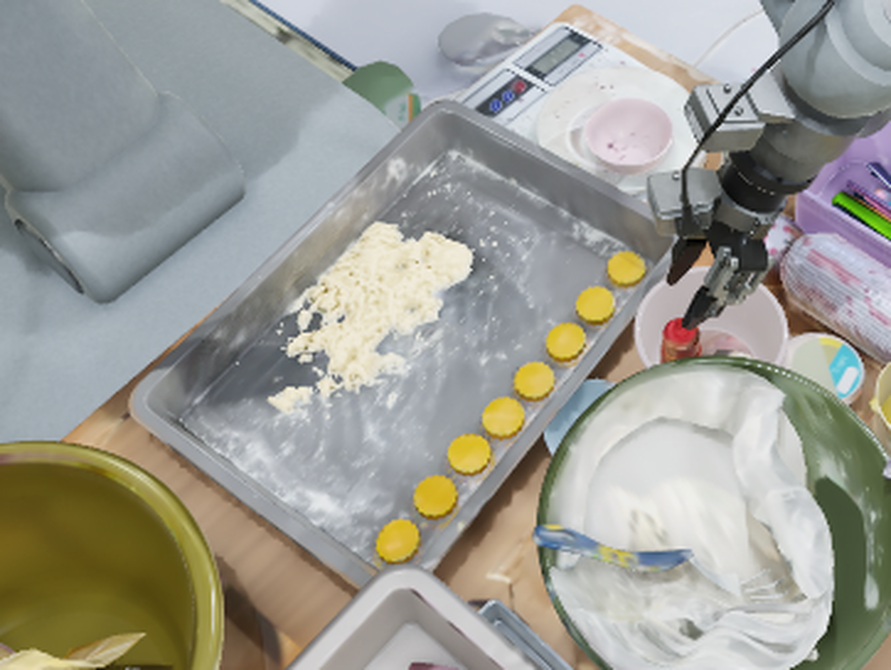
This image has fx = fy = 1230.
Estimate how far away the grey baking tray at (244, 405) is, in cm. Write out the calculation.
True span ≈ 42.4 cm
Edge pixels: (256, 514), (546, 148)
Apparent span = √((546 - 256)² + (514 - 148)²) = 467 px
Depth = focal length × true span / apparent span = 1230 × 42.4 / 467 = 111.7 cm
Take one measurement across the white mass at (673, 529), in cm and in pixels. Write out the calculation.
True span ≈ 19.2 cm
Edge pixels: (547, 561), (811, 495)
Apparent span = √((811 - 547)² + (561 - 495)²) = 272 px
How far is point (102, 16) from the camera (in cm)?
152.2
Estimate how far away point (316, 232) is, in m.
1.143
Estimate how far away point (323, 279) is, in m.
1.155
